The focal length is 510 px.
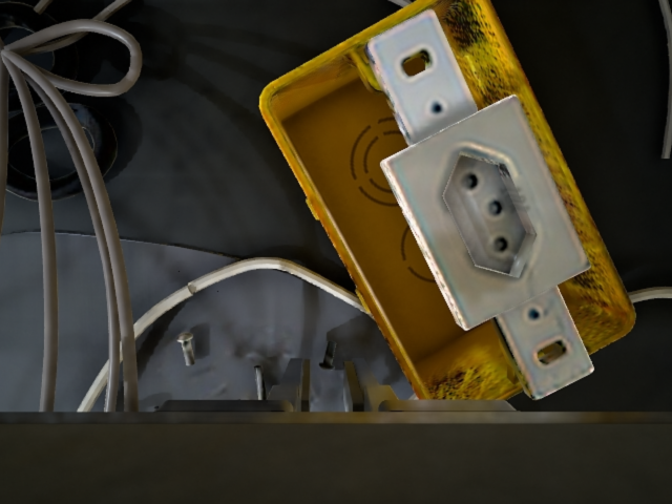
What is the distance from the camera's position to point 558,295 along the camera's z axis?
0.457 feet

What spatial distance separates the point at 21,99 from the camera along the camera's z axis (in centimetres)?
14.0

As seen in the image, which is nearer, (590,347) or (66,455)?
(66,455)

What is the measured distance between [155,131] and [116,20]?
0.04 metres

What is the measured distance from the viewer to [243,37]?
0.17 m

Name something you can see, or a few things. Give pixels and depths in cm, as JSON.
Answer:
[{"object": "white socket", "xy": [492, 172], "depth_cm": 13.7}, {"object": "grey wire coil", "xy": [36, 76], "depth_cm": 14.0}]

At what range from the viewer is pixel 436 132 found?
13.1 centimetres

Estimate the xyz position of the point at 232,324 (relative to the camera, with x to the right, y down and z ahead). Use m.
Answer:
(-0.037, 0.026, 0.184)

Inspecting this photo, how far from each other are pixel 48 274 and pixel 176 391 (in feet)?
0.27

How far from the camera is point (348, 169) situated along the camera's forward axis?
174 millimetres

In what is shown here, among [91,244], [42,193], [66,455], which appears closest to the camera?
[66,455]

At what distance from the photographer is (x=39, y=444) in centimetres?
7.5

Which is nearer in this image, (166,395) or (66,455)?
(66,455)

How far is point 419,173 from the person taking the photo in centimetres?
12.9

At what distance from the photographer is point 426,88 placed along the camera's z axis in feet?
0.42

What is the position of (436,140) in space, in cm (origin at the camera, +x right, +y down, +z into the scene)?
(2.5, -2.8, 12.8)

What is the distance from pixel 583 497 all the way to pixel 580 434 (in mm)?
20

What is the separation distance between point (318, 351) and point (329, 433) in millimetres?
107
